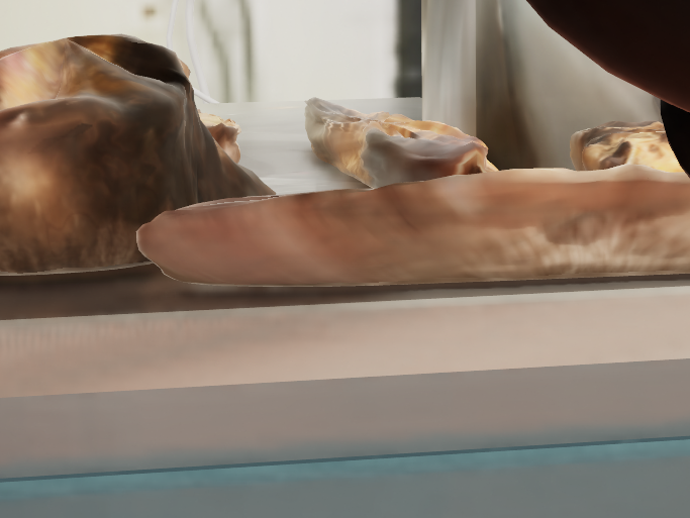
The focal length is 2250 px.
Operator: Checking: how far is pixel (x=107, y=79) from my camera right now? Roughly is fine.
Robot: 87 centimeters
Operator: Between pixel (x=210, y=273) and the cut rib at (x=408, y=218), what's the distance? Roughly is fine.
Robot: 7 centimeters
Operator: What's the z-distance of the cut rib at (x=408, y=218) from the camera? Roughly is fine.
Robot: 80 centimeters
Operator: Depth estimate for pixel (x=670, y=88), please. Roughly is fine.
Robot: 50 centimeters
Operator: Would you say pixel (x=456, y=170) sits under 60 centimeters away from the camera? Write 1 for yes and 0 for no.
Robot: 0
